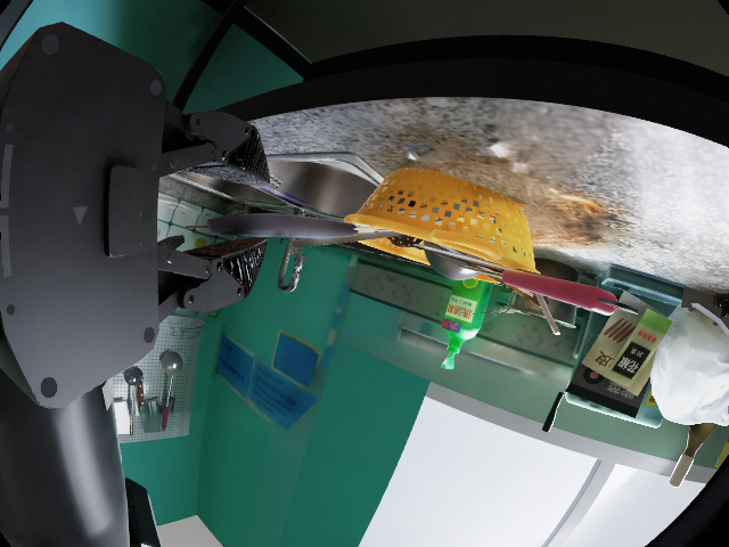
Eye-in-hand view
Input: Which direction, left or right, aligns the end effector with the grey spatula at 299,227? Tell me briefly.
Output: Right, judging by the image.
Input: What lateral offset do the fingertips have to make up to be aligned with the yellow basket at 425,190? Tell me briefly.
Output: Close to 0.115 meters to the right.
Input: Of the spot at pixel 292,225 and the spot at pixel 379,221, which do my fingertips lie closer to? Tell me briefly.
Output: The spot at pixel 292,225 is the closer one.
Input: How far do you have to raise or lower the gripper, in its own frame, to point straight at the grey spatula at 299,227? Tell me briefly.
Output: I'd say 0.011 meters down.
Input: From the tips of the fingers, how far forward along the approach axis is the grey spatula at 299,227? Tell me briefly.
Output: 0.027 meters along the approach axis.
Input: How far forward until the jaws are level with the yellow basket? Tell me briefly.
Output: 0.107 meters in the pointing direction.
Input: What is the distance that the fingertips are from the spot at pixel 312,243? Tell me briefly.
Output: Approximately 0.138 meters.
